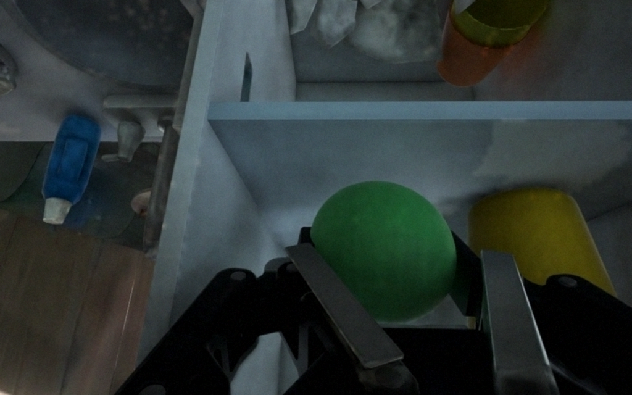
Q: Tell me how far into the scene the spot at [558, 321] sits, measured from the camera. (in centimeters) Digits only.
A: 11.4
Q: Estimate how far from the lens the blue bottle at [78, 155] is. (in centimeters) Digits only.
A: 39.8
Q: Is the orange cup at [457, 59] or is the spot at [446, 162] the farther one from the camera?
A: orange cup at [457, 59]
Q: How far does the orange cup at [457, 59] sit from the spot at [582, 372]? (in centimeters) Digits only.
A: 31.9
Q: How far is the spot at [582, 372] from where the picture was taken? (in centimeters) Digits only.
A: 11.1
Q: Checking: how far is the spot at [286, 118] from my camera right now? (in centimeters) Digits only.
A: 14.6
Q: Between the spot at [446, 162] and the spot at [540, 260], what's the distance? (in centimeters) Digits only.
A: 6.7
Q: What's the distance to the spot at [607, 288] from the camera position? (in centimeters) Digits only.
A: 17.1
